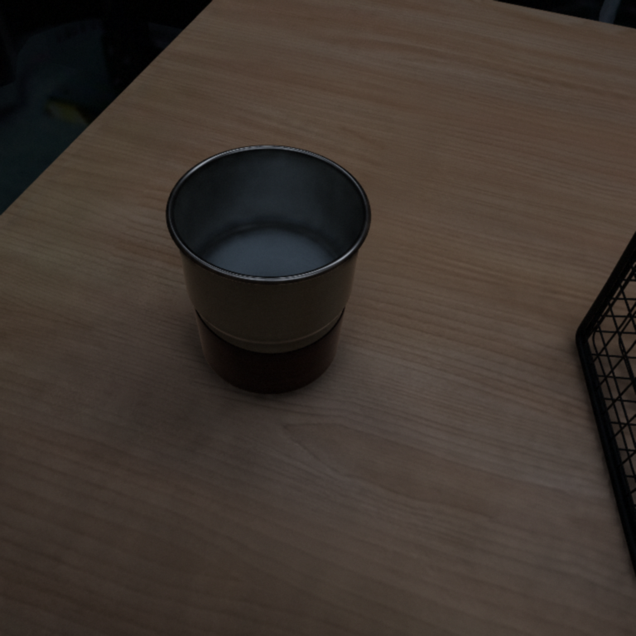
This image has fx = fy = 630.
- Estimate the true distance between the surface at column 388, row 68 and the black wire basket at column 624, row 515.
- Somewhere around 350 mm.
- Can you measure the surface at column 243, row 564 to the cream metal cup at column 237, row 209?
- Somewhere around 149 mm.
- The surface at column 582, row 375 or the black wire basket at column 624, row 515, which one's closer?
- That would be the black wire basket at column 624, row 515.
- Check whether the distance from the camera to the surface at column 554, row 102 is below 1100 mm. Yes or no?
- Yes
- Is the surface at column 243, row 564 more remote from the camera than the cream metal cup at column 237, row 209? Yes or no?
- No
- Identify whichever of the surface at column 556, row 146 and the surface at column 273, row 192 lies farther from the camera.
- Probably the surface at column 556, row 146.
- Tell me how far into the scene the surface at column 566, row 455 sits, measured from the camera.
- I'd estimate 276 mm.
